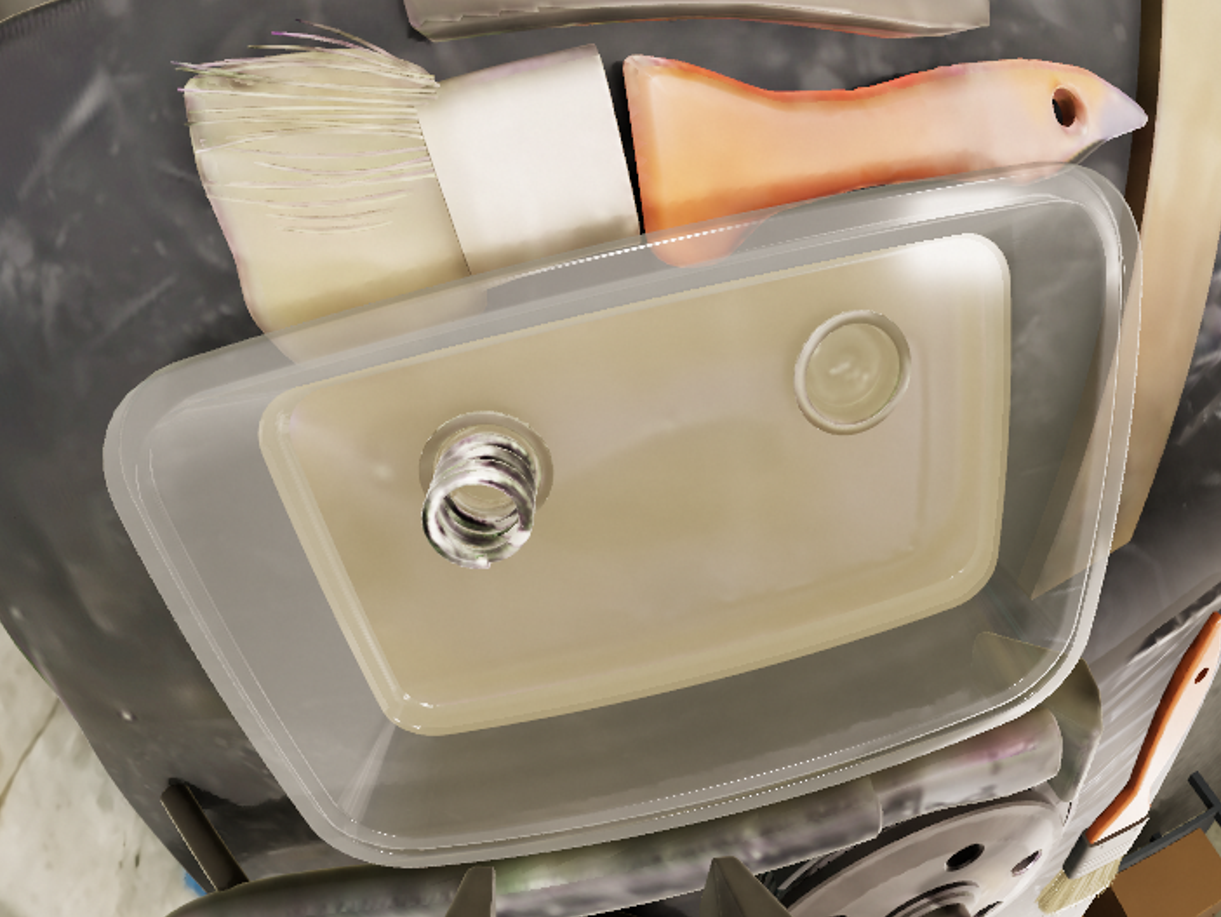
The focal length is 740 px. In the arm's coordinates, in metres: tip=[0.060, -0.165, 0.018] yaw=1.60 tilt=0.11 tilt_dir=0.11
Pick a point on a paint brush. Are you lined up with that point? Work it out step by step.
Paint brush: at (320, 232)
Where the gripper would land: (572, 603)
Error right in the image ≈ -0.043 m
Error up in the image ≈ 0.076 m
Image right, in the arm's axes = (cos(yaw), sin(yaw)) = (cos(1.60), sin(1.60)) = (-0.029, 1.000)
Image up, in the arm's axes = (-sin(yaw), cos(yaw)) = (-1.000, -0.029)
Move = error right * image right + error up * image up = -0.043 * (-0.029, 1.000) + 0.076 * (-1.000, -0.029) = (-0.075, -0.045) m
New position = tip + move = (0.060, -0.165) + (-0.075, -0.045) = (-0.015, -0.210) m
Length of the move = sqrt((-0.075)^2 + (-0.045)^2) = 0.087 m
Lined up (within 0.02 m)? 0.087 >= 0.02, so no
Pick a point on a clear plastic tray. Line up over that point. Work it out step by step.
Clear plastic tray: at (800, 467)
Where the gripper would land: (572, 603)
Error right in the image ≈ 0.044 m
Error up in the image ≈ 0.031 m
Image right, in the arm's axes = (cos(yaw), sin(yaw)) = (cos(1.60), sin(1.60)) = (-0.029, 1.000)
Image up, in the arm's axes = (-sin(yaw), cos(yaw)) = (-1.000, -0.029)
Move = error right * image right + error up * image up = 0.044 * (-0.029, 1.000) + 0.031 * (-1.000, -0.029) = (-0.032, 0.043) m
New position = tip + move = (0.060, -0.165) + (-0.032, 0.043) = (0.028, -0.122) m
Length of the move = sqrt((-0.032)^2 + 0.043^2) = 0.054 m
Lined up already (within 0.02 m)? 0.054 >= 0.02, so no
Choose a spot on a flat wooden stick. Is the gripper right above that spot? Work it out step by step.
Flat wooden stick: at (1194, 58)
Where the gripper would land: (572, 603)
Error right in the image ≈ 0.137 m
Error up in the image ≈ 0.126 m
Image right, in the arm's axes = (cos(yaw), sin(yaw)) = (cos(1.60), sin(1.60)) = (-0.029, 1.000)
Image up, in the arm's axes = (-sin(yaw), cos(yaw)) = (-1.000, -0.029)
Move = error right * image right + error up * image up = 0.137 * (-0.029, 1.000) + 0.126 * (-1.000, -0.029) = (-0.130, 0.133) m
New position = tip + move = (0.060, -0.165) + (-0.130, 0.133) = (-0.070, -0.032) m
Length of the move = sqrt((-0.130)^2 + 0.133^2) = 0.186 m
Lined up (within 0.02 m)? 0.186 >= 0.02, so no
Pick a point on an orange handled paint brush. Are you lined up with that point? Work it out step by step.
Orange handled paint brush: at (1202, 656)
Where the gripper would land: (572, 603)
Error right in the image ≈ 0.224 m
Error up in the image ≈ -0.048 m
Image right, in the arm's axes = (cos(yaw), sin(yaw)) = (cos(1.60), sin(1.60)) = (-0.029, 1.000)
Image up, in the arm's axes = (-sin(yaw), cos(yaw)) = (-1.000, -0.029)
Move = error right * image right + error up * image up = 0.224 * (-0.029, 1.000) + (-0.048) * (-1.000, -0.029) = (0.042, 0.225) m
New position = tip + move = (0.060, -0.165) + (0.042, 0.225) = (0.102, 0.060) m
Length of the move = sqrt(0.042^2 + 0.225^2) = 0.229 m
Lined up (within 0.02 m)? 0.229 >= 0.02, so no
